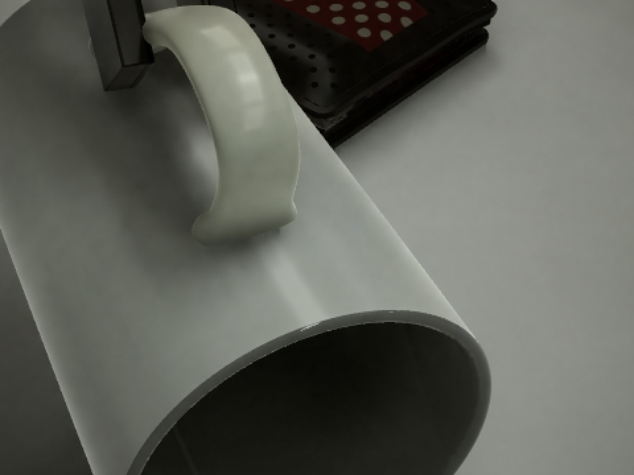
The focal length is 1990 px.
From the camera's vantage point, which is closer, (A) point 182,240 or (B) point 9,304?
(A) point 182,240

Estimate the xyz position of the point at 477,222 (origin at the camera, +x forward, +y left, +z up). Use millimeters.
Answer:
(567, -46, 4)

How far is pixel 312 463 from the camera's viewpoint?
452mm

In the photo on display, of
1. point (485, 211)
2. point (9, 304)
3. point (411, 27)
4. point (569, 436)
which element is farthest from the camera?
point (411, 27)

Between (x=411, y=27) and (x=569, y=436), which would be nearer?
(x=569, y=436)

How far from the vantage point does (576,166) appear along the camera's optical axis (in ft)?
1.935

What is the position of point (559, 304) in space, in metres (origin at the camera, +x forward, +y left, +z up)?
(0.538, -0.066, -0.018)

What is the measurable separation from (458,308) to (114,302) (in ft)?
0.519

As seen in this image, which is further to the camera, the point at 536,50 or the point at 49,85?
the point at 536,50

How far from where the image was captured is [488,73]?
24.81 inches

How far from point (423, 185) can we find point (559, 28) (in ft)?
0.333

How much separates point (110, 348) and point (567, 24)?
30.1 centimetres

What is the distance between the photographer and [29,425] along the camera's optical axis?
1.629 ft

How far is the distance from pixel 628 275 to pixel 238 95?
207 mm

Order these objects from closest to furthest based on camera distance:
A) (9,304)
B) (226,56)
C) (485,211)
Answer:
(226,56) → (9,304) → (485,211)

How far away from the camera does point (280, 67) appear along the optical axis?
0.593 metres

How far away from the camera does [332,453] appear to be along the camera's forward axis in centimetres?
45.2

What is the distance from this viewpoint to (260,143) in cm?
37.2

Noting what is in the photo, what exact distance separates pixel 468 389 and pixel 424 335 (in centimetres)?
1.9

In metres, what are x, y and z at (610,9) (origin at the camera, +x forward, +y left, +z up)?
(0.662, -0.098, 0.076)

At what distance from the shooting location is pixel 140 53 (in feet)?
1.314

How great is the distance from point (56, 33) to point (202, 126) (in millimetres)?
51

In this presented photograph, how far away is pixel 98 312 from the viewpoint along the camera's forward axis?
40.2 centimetres
